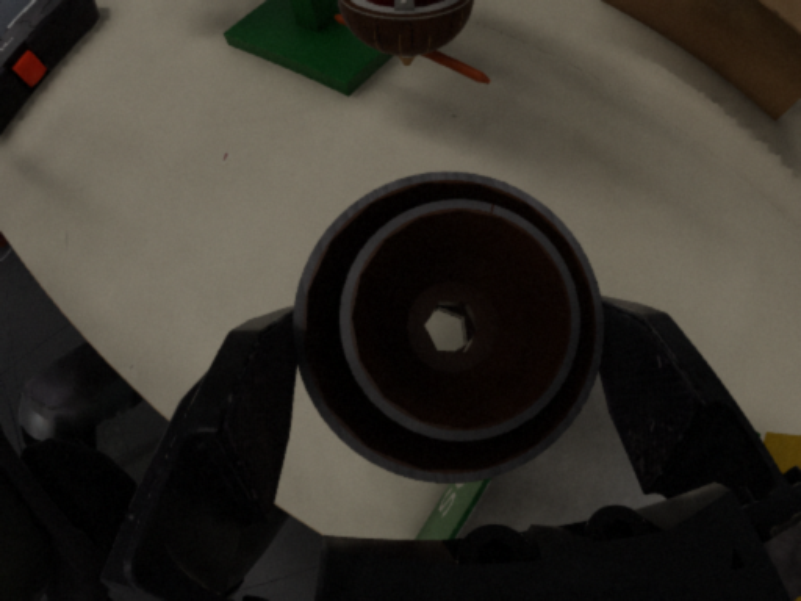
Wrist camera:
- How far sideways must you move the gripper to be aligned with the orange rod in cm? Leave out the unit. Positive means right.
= 2.7
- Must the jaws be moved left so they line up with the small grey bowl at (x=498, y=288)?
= No.
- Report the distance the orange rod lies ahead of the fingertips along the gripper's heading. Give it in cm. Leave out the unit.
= 14.1
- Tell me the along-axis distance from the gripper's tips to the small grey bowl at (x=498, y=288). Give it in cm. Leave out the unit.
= 1.3
